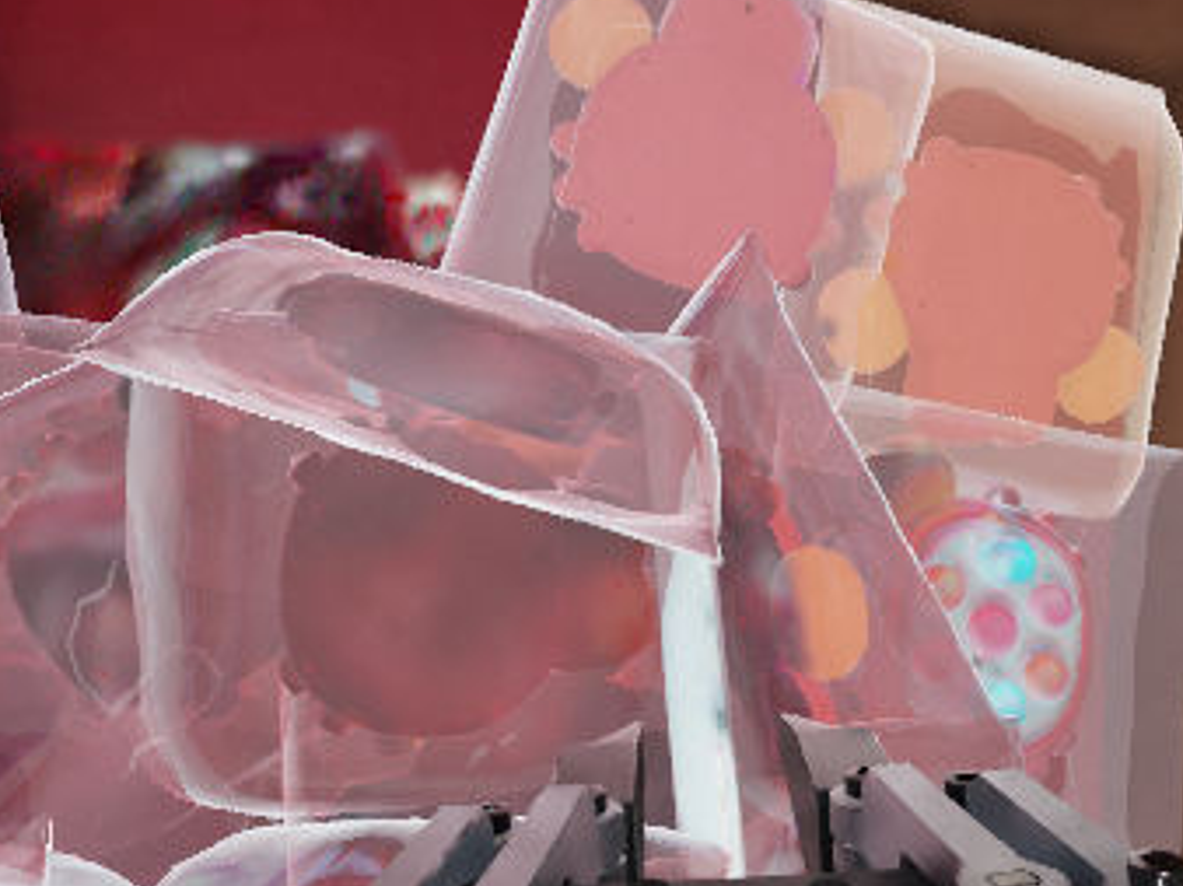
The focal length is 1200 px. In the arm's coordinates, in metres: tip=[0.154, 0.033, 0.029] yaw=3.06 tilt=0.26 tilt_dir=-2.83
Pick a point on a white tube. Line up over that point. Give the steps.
White tube: at (687, 635)
Where the gripper would land: (626, 674)
Gap right in the picture ≈ 0.014 m
Gap up in the picture ≈ 0.009 m
Picture right, in the arm's axes = (cos(yaw), sin(yaw)) = (cos(3.06), sin(3.06)) = (-0.997, 0.082)
Picture up, in the arm's axes = (-sin(yaw), cos(yaw)) = (-0.082, -0.997)
Move = gap right × picture right + gap up × picture up = 0.014 × (-0.997, 0.082) + 0.009 × (-0.082, -0.997) = (-0.015, -0.008) m
Target = tip + move = (0.154, 0.033) + (-0.015, -0.008) = (0.139, 0.025) m
Distance to move = √((-0.015)² + (-0.008)²) = 0.017 m
Lined up to begin with (within 0.02 m)? 0.017 < 0.02, so yes
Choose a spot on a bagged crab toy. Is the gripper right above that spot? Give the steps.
Bagged crab toy: at (1002, 148)
Where the gripper would land: (626, 674)
Gap right in the picture ≈ 0.136 m
Gap up in the picture ≈ 0.145 m
Picture right, in the arm's axes = (cos(yaw), sin(yaw)) = (cos(3.06), sin(3.06)) = (-0.997, 0.082)
Picture up, in the arm's axes = (-sin(yaw), cos(yaw)) = (-0.082, -0.997)
Move = gap right × picture right + gap up × picture up = 0.136 × (-0.997, 0.082) + 0.145 × (-0.082, -0.997) = (-0.147, -0.133) m
Target = tip + move = (0.154, 0.033) + (-0.147, -0.133) = (0.007, -0.100) m
Distance to move = √((-0.147)² + (-0.133)²) = 0.198 m
Lined up (within 0.02 m)? 0.198 ≥ 0.02, so no
